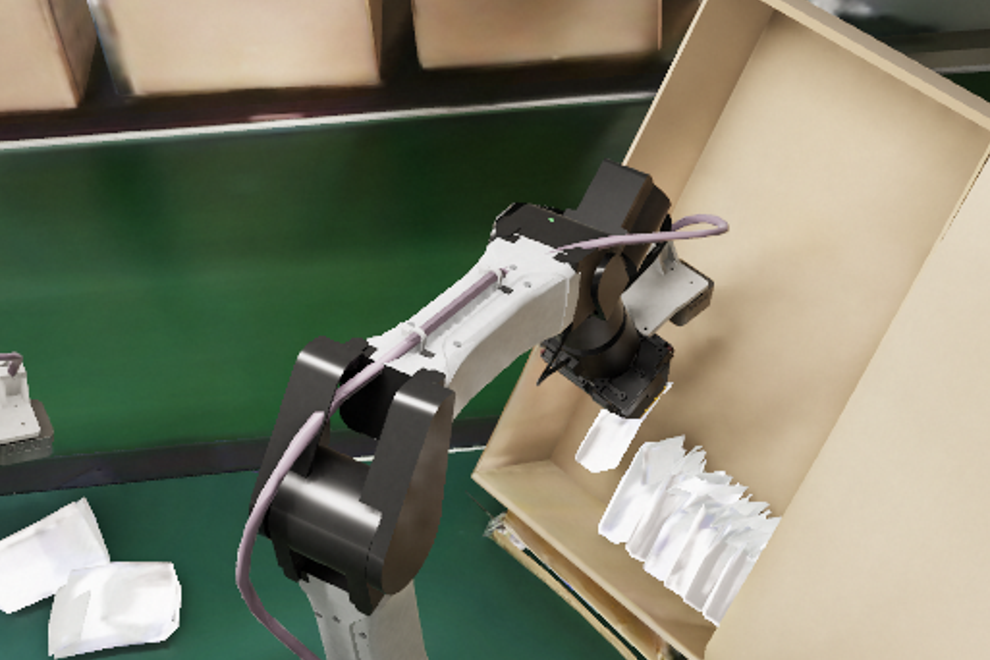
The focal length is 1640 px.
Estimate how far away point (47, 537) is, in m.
1.376
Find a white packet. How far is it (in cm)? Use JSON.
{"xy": [118, 608], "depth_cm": 133.1}
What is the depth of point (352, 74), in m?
1.789
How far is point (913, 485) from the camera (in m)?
1.163
